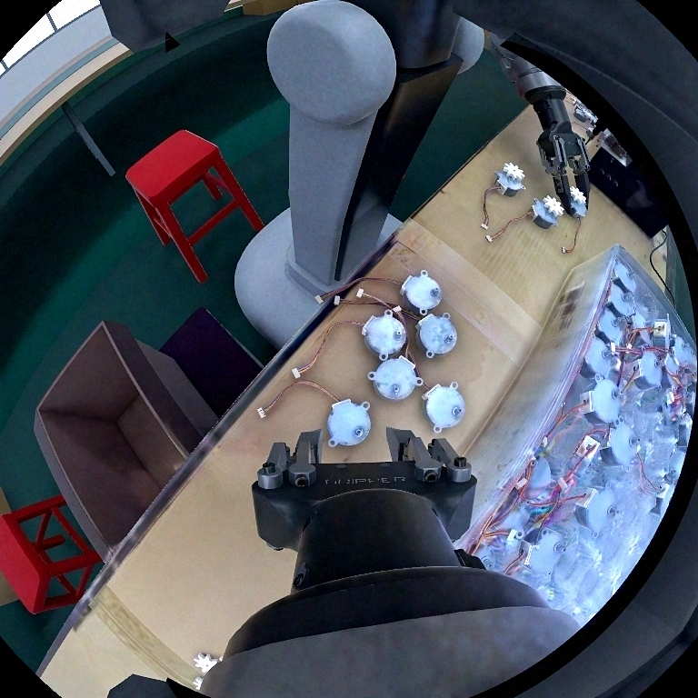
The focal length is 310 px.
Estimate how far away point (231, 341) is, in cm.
66.8
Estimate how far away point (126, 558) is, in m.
0.227
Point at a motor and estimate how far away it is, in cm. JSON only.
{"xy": [658, 339], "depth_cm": 21.7}
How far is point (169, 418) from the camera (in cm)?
38.3
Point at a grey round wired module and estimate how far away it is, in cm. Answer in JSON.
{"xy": [346, 417], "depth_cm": 26.3}
